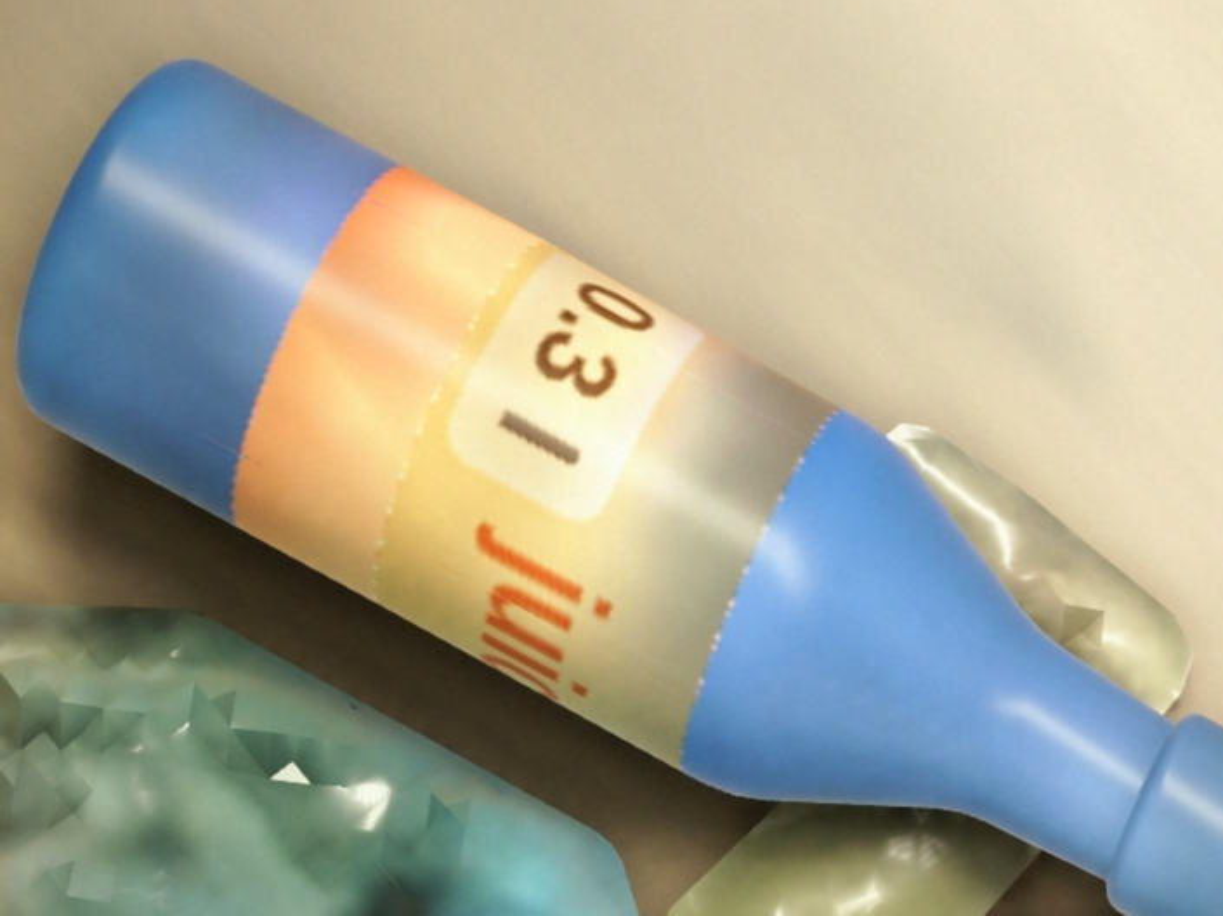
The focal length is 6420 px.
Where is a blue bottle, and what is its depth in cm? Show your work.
Pixel: (529, 542)
Edge pixels: (575, 712), (765, 366)
Apparent size = sqrt((765 - 575)^2 + (712 - 366)^2) = 395 px
Physical size ≈ 3.4 cm
Distance from the camera = focal length * physical size / apparent size = 6420 * 3.4 / 395 = 55.3 cm
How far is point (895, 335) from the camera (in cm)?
57.7
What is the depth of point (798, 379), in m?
0.576
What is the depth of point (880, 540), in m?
0.541
